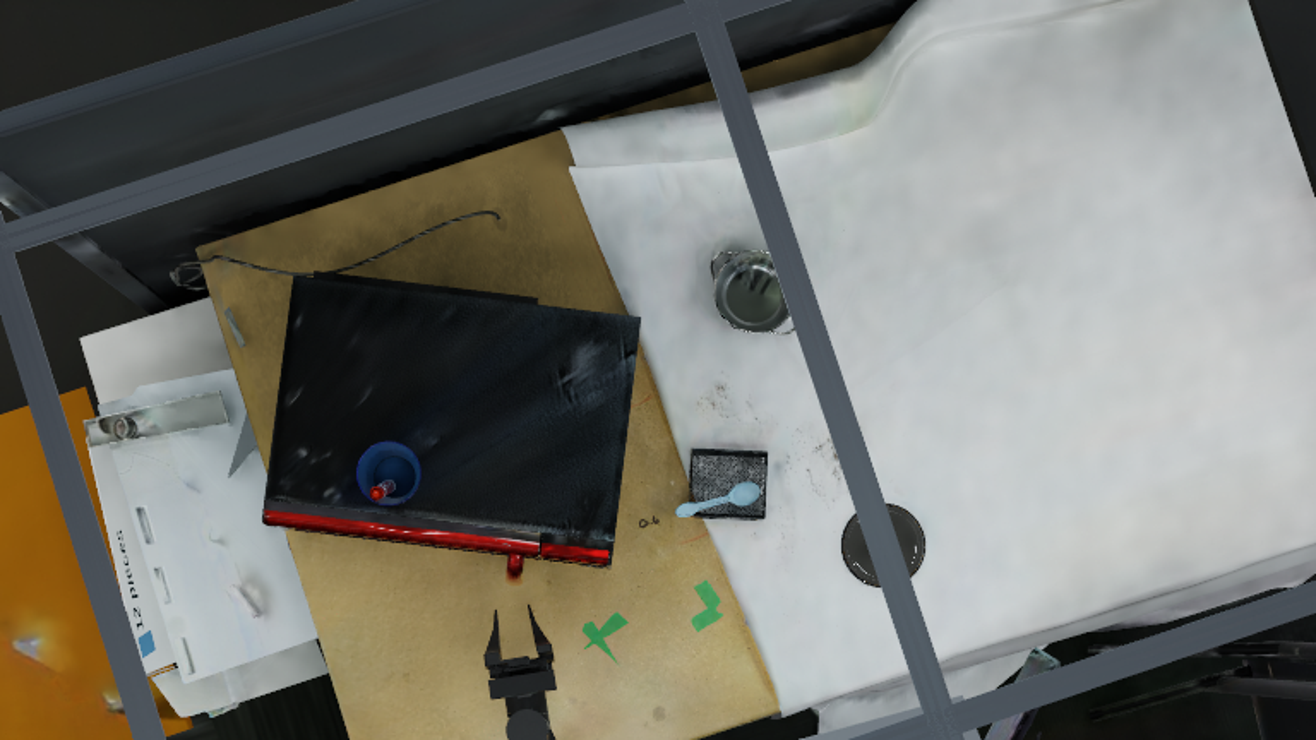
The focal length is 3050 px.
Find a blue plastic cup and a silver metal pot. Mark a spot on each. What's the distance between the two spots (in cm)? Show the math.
Blue plastic cup: at (389, 458), depth: about 415.6 cm
Silver metal pot: at (737, 290), depth: about 448.0 cm
Gap across the image: about 53.7 cm
Depth gap = 448.0 - 415.6 = 32.4 cm
Distance = sqrt(gap across the image^2 + depth gap^2) = sqrt(53.7^2 + 32.4^2) = 62.7 cm
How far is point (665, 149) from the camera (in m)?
4.42
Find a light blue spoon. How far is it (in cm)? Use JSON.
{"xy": [739, 497], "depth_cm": 443.4}
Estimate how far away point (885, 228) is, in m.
4.50
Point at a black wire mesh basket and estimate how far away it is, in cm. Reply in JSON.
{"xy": [742, 518], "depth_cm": 438.8}
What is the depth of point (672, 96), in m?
4.51
